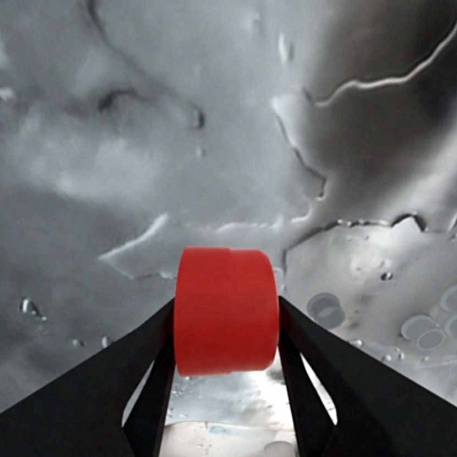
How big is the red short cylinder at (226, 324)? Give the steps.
True size ~ 5.3 cm
Opposite edges: (226, 247), (226, 374)
Size in pixels = 374 - 247 = 127 px
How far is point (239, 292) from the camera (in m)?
0.087
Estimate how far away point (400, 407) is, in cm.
4.4
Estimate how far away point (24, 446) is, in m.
0.037
